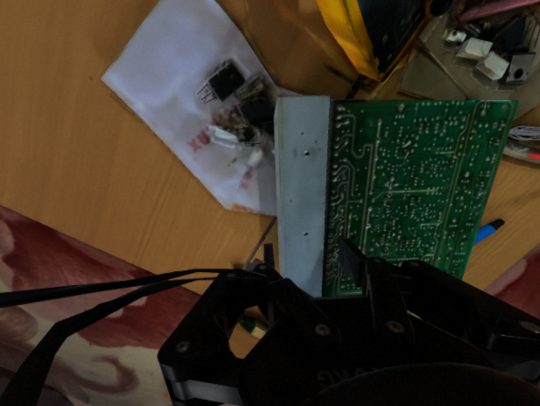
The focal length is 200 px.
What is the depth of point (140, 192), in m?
0.27
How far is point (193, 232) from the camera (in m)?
0.28
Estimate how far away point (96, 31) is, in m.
0.21
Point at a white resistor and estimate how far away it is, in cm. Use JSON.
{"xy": [496, 65], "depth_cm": 19.8}
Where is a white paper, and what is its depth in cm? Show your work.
Location: (184, 25)
Edges: (170, 149), (260, 62)
Size in pixels = sqrt((260 - 170)**2 + (149 - 62)**2) = 125 px
Real size ~ 13.6 cm
Depth = focal length * real size / size in pixels = 200 * 13.6 / 125 = 21.8 cm
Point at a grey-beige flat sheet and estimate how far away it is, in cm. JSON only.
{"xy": [438, 73], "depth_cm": 21.0}
